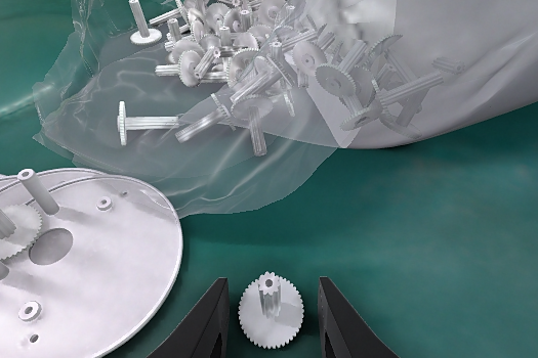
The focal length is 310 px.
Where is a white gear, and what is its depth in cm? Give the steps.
Location: (277, 306)
Edge pixels: (248, 288), (296, 336)
Apparent size = sqrt((296 - 248)^2 + (336 - 288)^2) = 68 px
Physical size: about 2.0 cm
Distance from the camera = focal length * physical size / apparent size = 310 * 2.0 / 68 = 9.1 cm
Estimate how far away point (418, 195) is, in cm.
13.2
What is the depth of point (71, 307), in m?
0.098
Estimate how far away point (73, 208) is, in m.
0.120
